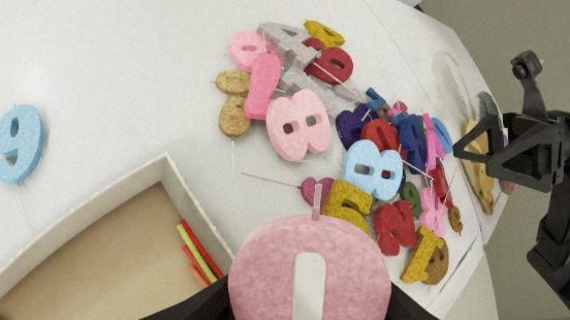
Prompt: How deep is the pink number near (256, 103) relative to the fingertips, in the gripper's pointing direction?
Response: 15.2 centimetres

Prompt: whats the distance to the light blue number candle near (28, 146) from the gripper fingers
Response: 24.1 centimetres

Prompt: How far is the small green number near (409, 187) beyond where the jaws currently end, along the gripper axis?
Response: 22.4 centimetres

Prompt: Is the pink number near (256, 103) to the gripper's left or to its right?
Response: left

Prompt: What's the sideways correction so the jaws line up with the small green number near (409, 187)?
Response: right: 12.3 centimetres

